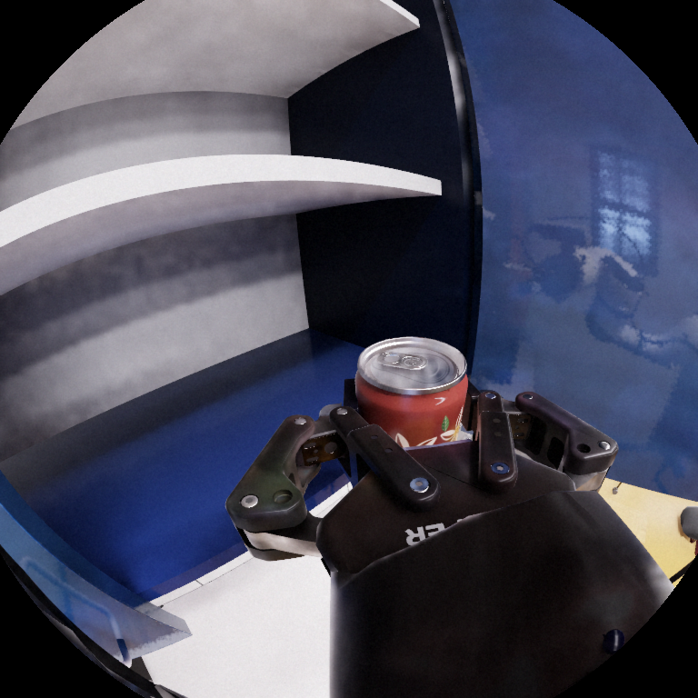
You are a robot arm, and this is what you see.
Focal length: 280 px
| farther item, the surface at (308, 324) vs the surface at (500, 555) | The surface at (308, 324). |
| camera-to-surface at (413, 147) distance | 27.1 cm. |
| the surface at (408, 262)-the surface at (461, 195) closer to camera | The surface at (461, 195). |
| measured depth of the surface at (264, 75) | 27.6 cm. |
